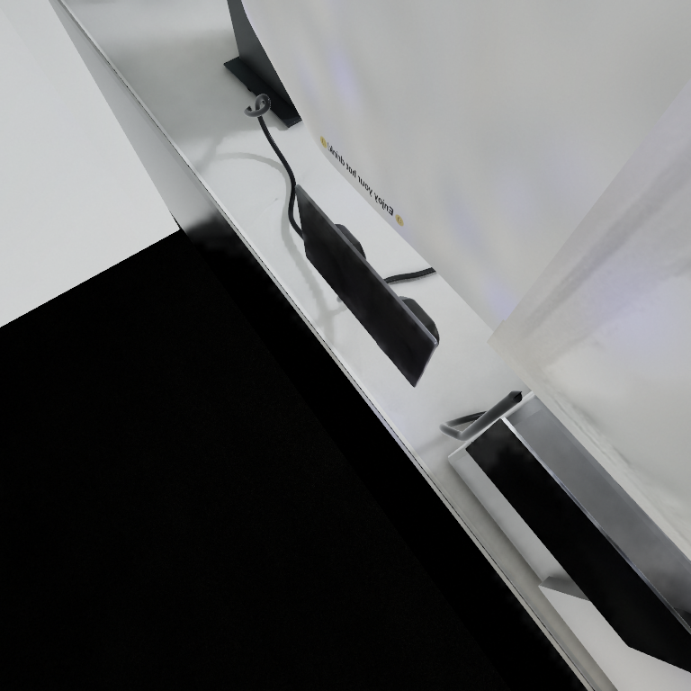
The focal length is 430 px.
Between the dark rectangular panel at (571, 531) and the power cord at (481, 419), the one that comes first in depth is the dark rectangular panel.
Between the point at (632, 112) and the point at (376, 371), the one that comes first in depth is the point at (632, 112).
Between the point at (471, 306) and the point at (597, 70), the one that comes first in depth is the point at (597, 70).
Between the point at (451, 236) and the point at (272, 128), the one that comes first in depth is the point at (451, 236).
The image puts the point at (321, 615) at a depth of 1178mm.
